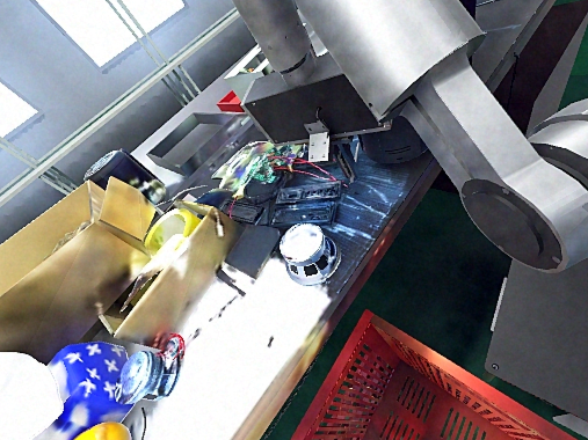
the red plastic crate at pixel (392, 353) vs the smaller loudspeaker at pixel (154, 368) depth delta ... 53.2 cm
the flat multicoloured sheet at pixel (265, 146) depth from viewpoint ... 57.9 cm
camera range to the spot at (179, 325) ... 36.1 cm
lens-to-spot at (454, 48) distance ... 10.7 cm
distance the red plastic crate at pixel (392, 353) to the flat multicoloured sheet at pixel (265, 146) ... 79.4 cm
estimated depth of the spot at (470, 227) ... 111.3 cm
